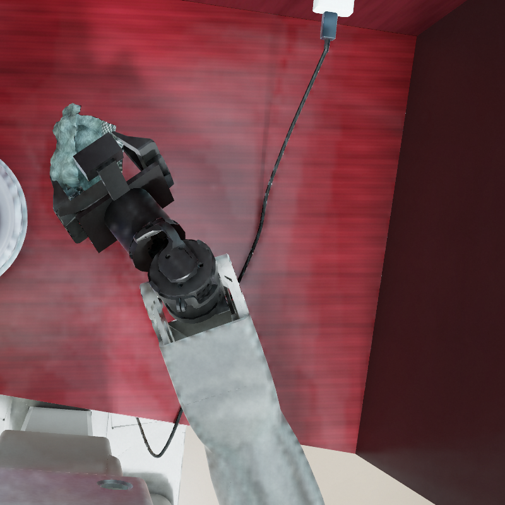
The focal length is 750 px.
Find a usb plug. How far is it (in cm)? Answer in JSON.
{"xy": [327, 33], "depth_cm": 83.0}
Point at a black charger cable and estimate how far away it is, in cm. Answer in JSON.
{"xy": [308, 91], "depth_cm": 85.6}
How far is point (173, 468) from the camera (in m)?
1.474
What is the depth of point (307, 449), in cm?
177.3
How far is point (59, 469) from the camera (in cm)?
92.8
